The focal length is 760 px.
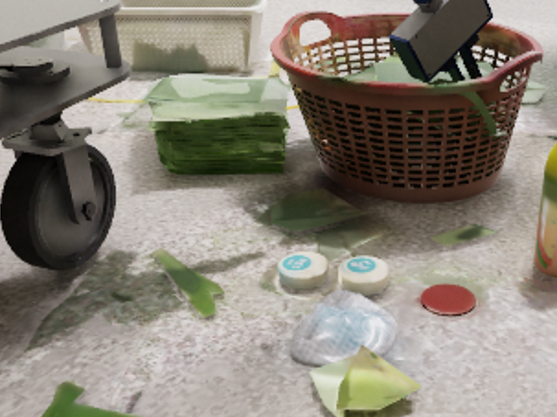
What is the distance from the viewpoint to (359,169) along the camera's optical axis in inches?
48.66

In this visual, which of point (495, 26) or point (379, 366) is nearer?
point (379, 366)

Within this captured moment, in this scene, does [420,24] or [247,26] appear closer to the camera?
[420,24]

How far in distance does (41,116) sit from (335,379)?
42.9 cm

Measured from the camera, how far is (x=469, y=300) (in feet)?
3.182

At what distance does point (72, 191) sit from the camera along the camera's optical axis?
1.024 metres

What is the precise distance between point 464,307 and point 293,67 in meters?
0.461

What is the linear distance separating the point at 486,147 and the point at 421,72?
0.183m

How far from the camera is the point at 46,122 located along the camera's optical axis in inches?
39.32

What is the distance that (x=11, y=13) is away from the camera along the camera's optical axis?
91.8 cm

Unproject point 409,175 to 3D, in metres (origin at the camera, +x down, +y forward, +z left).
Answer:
(-0.053, 1.198, -0.209)

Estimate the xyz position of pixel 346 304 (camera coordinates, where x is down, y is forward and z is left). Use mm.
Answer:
(122, 966, -88)

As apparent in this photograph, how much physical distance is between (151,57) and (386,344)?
1.239 meters

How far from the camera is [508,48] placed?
1.342 m

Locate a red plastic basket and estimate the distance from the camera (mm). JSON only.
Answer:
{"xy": [524, 46], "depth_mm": 1287}

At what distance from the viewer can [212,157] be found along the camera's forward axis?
4.455 feet

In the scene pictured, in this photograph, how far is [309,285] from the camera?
1.021 metres

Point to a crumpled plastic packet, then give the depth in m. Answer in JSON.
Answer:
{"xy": [326, 342], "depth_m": 0.893}

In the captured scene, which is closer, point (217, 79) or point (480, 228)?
point (480, 228)

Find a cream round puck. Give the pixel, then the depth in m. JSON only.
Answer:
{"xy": [307, 269], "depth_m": 1.028}
